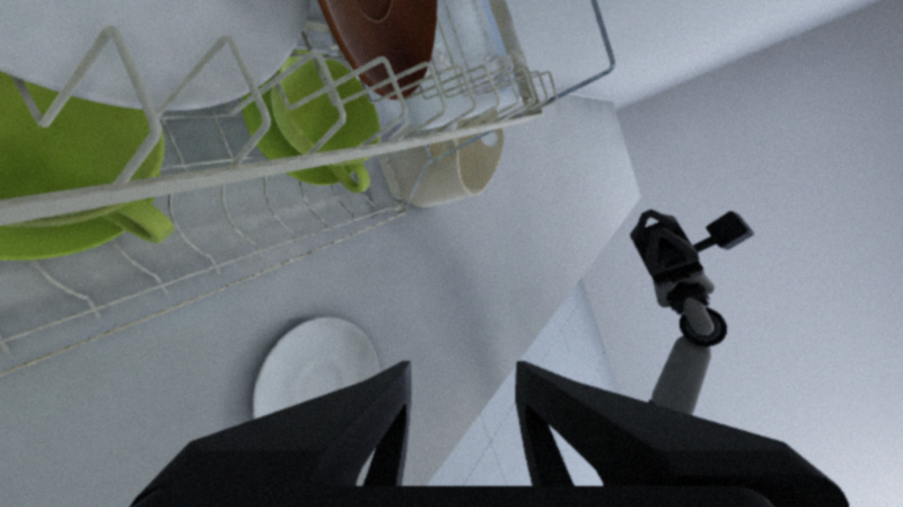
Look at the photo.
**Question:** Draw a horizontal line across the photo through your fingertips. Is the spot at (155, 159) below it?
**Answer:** No

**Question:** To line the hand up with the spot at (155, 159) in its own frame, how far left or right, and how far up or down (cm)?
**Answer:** Left 18.3cm, up 7.5cm

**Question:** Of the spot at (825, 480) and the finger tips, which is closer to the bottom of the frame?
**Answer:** The spot at (825, 480)

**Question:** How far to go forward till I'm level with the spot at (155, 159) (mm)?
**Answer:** Around 113mm

